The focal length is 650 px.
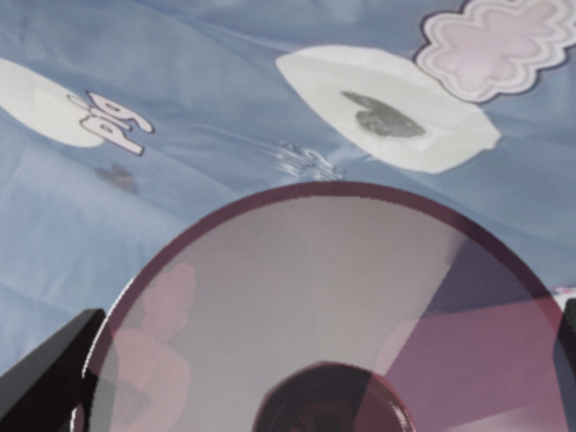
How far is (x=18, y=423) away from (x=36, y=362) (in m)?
0.011

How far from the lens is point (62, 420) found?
9.0cm

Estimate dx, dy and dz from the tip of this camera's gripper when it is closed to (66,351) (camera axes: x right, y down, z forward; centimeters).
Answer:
(-3.9, 0.0, -1.7)

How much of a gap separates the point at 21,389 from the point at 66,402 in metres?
0.011

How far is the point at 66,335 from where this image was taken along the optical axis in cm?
9.6

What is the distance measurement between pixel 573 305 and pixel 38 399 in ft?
0.259

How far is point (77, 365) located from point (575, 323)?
76 mm

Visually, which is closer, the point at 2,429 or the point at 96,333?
the point at 2,429

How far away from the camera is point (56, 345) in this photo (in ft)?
0.305

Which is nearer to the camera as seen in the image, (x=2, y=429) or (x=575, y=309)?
(x=2, y=429)

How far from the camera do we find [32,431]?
0.268 ft

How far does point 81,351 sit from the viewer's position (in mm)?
97

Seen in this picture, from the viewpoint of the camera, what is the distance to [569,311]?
10.3 centimetres

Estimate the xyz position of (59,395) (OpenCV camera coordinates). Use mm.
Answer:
(-31, 24, 89)

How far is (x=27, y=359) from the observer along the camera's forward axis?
0.293 ft

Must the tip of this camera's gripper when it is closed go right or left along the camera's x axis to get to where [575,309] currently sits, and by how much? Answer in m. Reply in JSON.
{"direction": "right", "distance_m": 0.037}

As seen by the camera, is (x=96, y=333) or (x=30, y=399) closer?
(x=30, y=399)

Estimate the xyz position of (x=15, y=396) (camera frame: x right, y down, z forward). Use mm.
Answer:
(-33, 22, 80)

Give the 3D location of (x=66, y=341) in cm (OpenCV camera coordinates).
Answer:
(-3.2, 1.8, 9.4)

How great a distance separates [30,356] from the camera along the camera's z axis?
0.090 metres

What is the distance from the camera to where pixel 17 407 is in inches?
3.08

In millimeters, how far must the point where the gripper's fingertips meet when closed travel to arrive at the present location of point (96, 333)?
38
